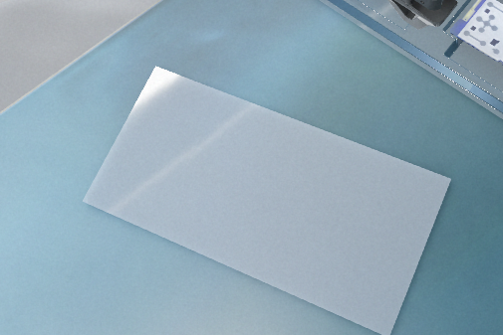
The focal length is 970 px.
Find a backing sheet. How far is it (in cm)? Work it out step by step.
Pixel: (238, 210)
Endpoints: (117, 137), (420, 258)
Size in pixels = √((420 − 117)² + (258 − 137)²) = 326 px
Physical size ≈ 25.5 cm
Distance = focal length × physical size ÷ size in pixels = 970 × 25.5 ÷ 326 = 75.9 cm
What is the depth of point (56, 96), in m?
0.810
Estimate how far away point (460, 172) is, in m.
0.729
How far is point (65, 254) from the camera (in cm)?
74.5
